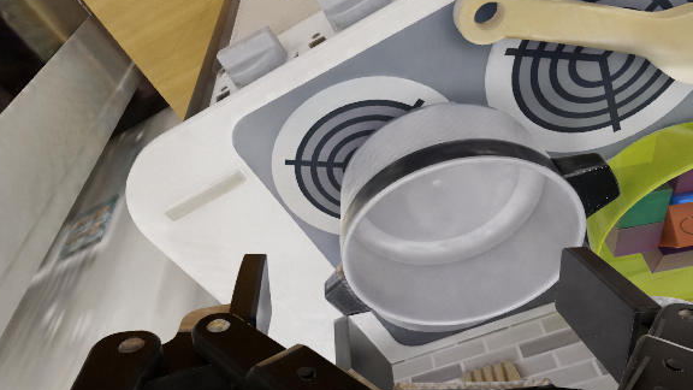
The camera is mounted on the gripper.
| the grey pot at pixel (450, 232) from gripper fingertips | 0.18 m |
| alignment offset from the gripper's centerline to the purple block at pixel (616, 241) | 0.15 m right, then 0.05 m down |
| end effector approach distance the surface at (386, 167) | 0.08 m |
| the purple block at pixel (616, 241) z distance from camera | 0.30 m |
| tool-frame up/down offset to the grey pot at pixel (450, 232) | 0.05 m down |
